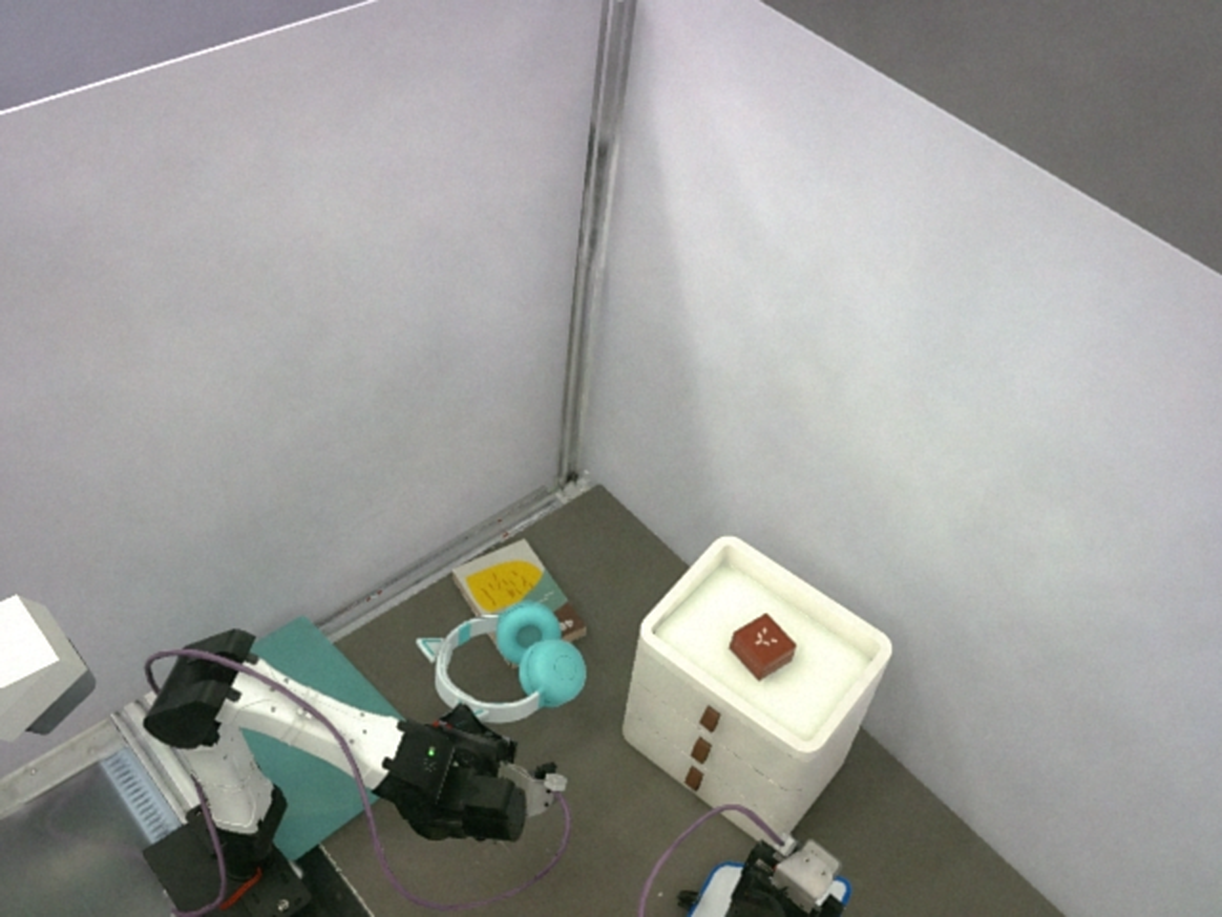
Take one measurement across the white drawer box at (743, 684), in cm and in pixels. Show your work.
True span ≈ 33.2 cm
Opposite edges: (643, 619), (847, 752)
Span in pixels = √((847 − 643)² + (752 − 619)²) = 244 px
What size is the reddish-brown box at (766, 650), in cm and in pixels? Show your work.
True span ≈ 6.7 cm
Opposite edges: (744, 626), (780, 666)
Span in pixels = √((780 − 744)² + (666 − 626)²) = 54 px
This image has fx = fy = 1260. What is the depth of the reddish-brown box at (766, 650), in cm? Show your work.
Depth = focal length × true span / span in pixels = 1260 × 6.7 / 54 = 156.3 cm
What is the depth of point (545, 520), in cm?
203.3
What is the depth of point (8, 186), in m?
1.168
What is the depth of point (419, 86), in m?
1.419
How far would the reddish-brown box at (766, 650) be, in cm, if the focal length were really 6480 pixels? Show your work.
Depth = focal length × true span / span in pixels = 6480 × 6.7 / 54 = 804.0 cm
